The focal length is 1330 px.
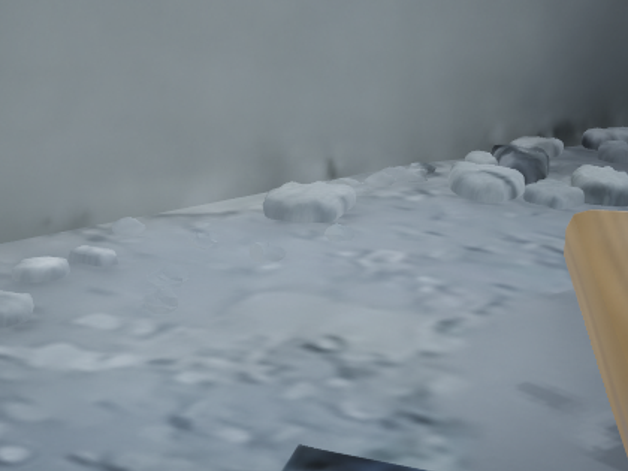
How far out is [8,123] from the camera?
1.599ft

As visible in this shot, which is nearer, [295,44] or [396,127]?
[295,44]

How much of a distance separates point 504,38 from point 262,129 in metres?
0.152

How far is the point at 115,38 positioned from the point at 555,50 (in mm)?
262

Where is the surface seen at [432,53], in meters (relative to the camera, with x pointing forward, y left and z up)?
(0.623, -0.055, 0.085)

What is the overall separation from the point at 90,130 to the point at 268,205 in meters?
0.077

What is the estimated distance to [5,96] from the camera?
0.484 meters

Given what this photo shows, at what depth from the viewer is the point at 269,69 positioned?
0.562 metres

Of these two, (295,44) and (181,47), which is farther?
(295,44)

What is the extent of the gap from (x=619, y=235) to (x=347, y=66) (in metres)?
0.198

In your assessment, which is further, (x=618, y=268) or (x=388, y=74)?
(x=388, y=74)

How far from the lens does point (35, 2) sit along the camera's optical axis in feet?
1.586

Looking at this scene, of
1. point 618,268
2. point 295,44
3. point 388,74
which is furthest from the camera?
point 388,74

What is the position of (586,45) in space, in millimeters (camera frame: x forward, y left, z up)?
(695, -141, 98)

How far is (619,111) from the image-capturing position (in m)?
0.727

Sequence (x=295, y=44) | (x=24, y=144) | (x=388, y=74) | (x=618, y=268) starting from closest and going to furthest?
(x=618, y=268) < (x=24, y=144) < (x=295, y=44) < (x=388, y=74)

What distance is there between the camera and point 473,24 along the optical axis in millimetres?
637

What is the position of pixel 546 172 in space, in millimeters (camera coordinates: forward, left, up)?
(604, -105, 28)

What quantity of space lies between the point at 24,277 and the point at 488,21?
0.289m

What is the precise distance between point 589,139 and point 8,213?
1.084ft

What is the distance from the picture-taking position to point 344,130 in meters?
0.598

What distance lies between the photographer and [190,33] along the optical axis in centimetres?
53.2

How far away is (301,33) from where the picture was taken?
0.569 m
